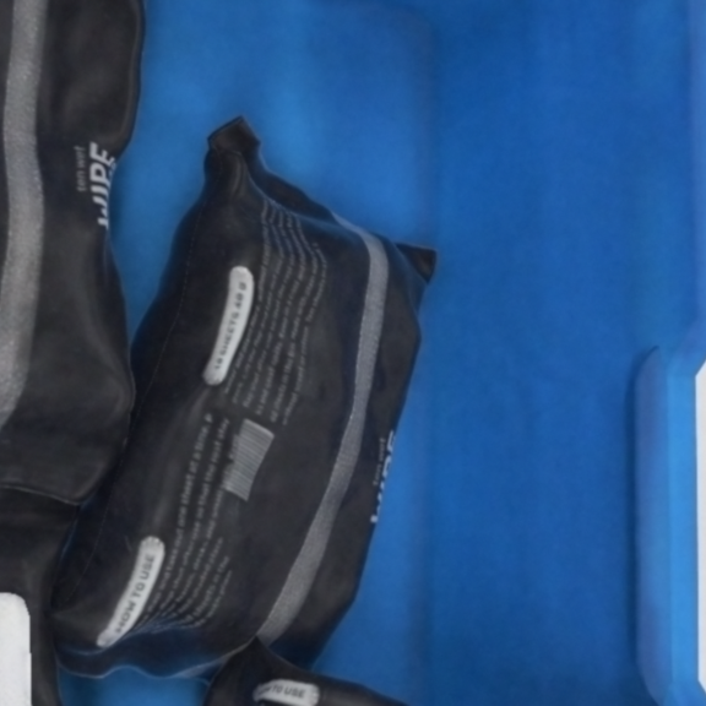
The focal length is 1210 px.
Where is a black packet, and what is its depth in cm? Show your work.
Pixel: (307, 346)
Opposite edges: (176, 676), (327, 207)
Apparent size = √((327 - 176)² + (676 - 207)²) = 493 px
Physical size ≈ 11.4 cm
Distance from the camera = focal length · physical size / apparent size = 1210 · 11.4 / 493 = 28.0 cm
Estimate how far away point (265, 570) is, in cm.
25.6
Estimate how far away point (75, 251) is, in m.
0.233
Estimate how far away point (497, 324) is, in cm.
30.2
